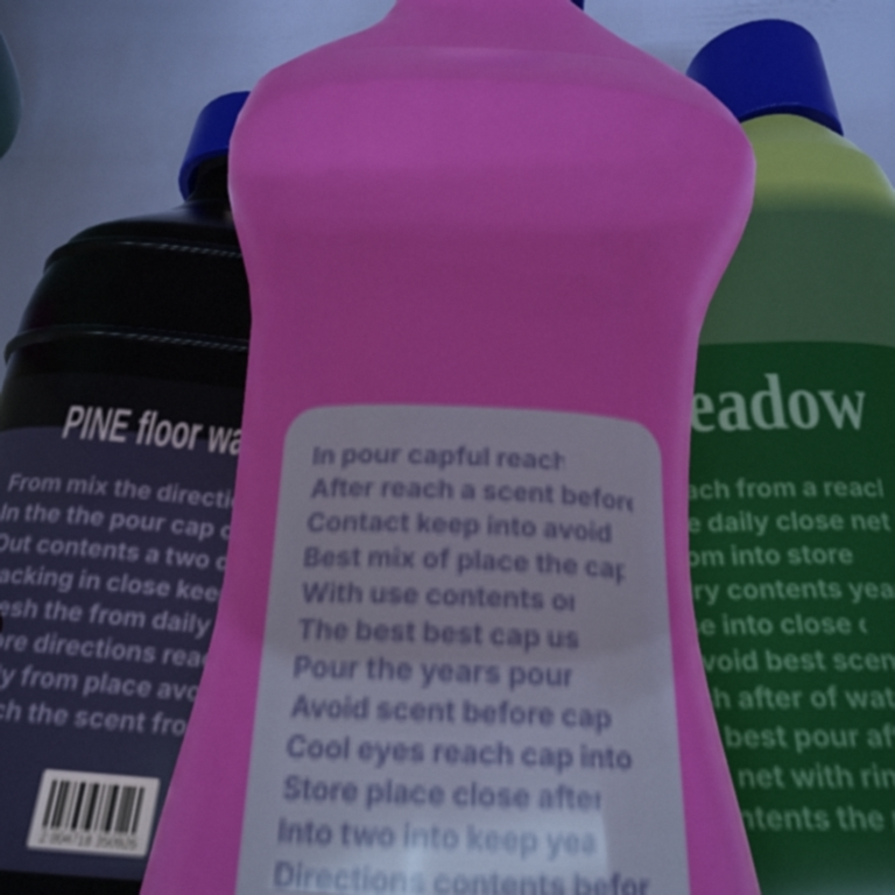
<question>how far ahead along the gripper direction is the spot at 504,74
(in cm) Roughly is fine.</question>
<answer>6 cm or so.</answer>
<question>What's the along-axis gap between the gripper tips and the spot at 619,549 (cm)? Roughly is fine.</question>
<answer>2 cm from the fingertips.</answer>
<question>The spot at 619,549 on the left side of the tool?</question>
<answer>no</answer>
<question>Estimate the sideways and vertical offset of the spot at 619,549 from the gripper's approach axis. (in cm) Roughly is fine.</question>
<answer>To center the spot at 619,549 on the tool axis, the gripper moves 2 cm right and 1 cm down.</answer>
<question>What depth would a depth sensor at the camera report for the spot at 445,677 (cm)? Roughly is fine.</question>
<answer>Approximately 9 cm.</answer>
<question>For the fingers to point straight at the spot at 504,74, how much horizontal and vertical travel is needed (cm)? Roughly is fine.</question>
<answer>1 cm right and 4 cm up to line up with the spot at 504,74.</answer>
